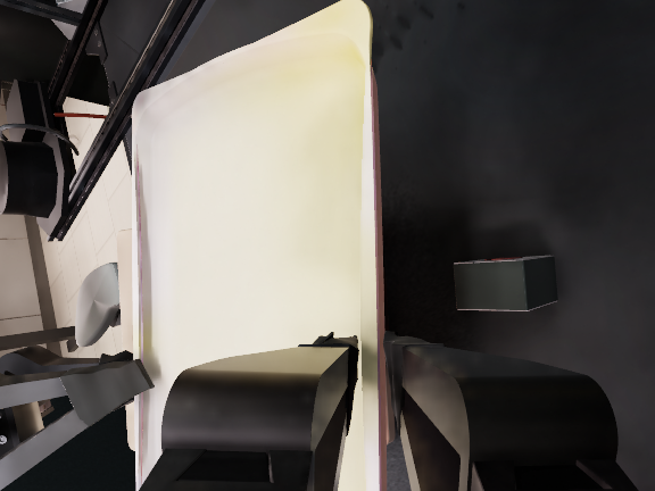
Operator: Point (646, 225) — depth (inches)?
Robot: Around 7.7 in
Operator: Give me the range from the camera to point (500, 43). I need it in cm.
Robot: Around 24.0 cm
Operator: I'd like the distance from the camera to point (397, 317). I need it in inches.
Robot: Around 11.6 in
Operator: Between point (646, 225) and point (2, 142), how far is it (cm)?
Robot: Around 75.5 cm
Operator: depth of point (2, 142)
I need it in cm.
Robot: Around 67.1 cm
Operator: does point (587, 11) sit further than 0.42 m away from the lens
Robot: No
